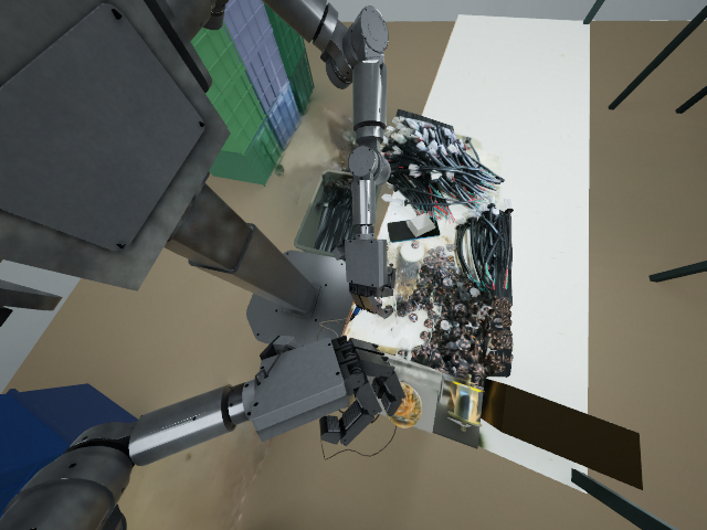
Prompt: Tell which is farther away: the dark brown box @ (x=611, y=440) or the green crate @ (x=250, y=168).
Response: green crate

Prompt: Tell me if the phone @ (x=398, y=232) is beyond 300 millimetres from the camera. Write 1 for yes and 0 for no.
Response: 1

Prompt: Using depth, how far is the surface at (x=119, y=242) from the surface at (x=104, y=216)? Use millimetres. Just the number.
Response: 33

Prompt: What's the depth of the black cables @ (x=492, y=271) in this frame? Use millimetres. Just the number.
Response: 608

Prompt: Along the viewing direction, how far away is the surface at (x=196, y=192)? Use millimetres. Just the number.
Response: 369

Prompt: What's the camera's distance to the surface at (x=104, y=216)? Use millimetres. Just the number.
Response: 249

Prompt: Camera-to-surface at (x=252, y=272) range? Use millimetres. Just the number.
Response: 569

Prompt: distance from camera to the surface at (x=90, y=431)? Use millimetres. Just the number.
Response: 225

